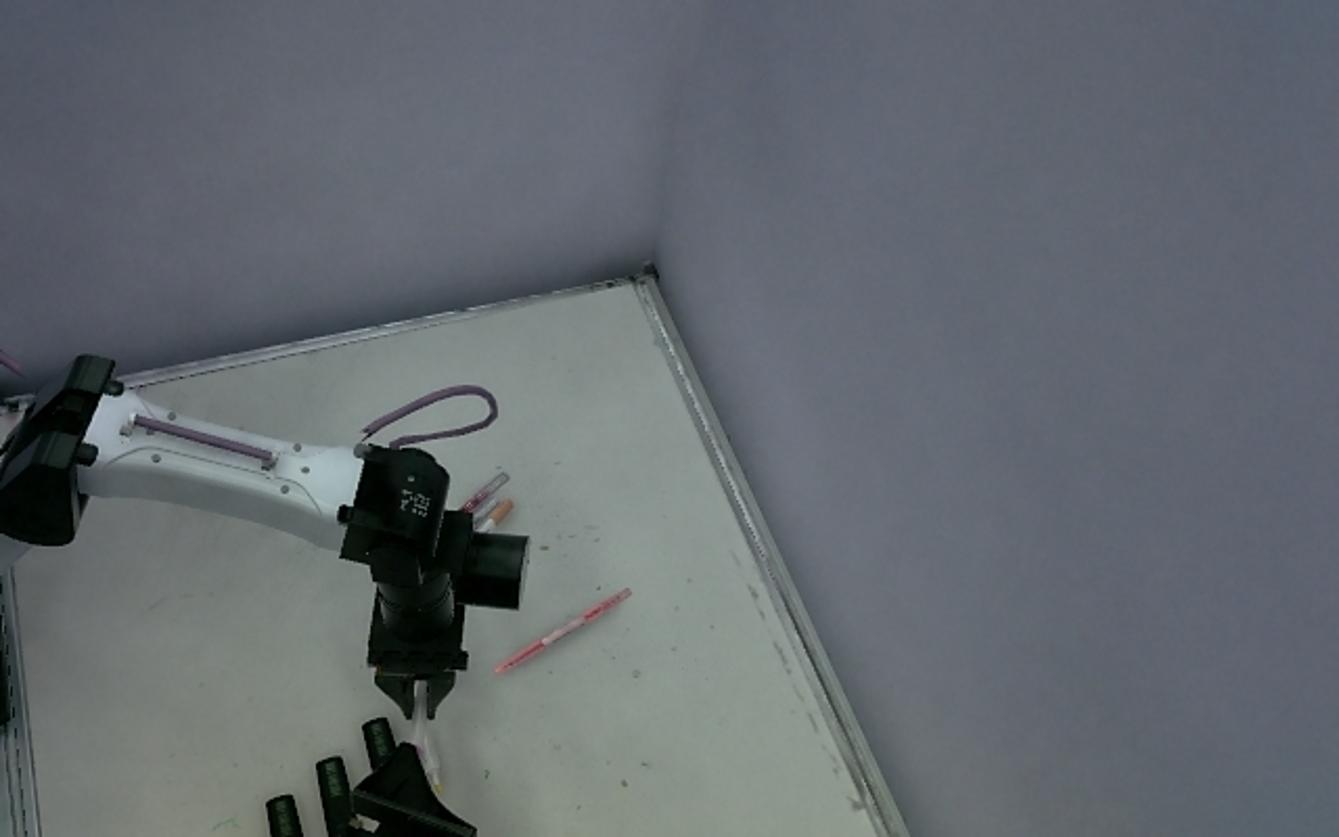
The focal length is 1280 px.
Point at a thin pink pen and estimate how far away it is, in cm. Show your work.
Location: (503, 668)
Edges: (494, 672), (602, 607)
Size in the image = √((602 - 494)² + (672 - 607)²) = 126 px
Real size ≈ 12.4 cm
Depth = focal length · real size / size in the image = 1280 · 12.4 / 126 = 126.0 cm
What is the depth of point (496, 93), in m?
1.268
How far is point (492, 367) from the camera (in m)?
1.435
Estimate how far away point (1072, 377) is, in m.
0.820
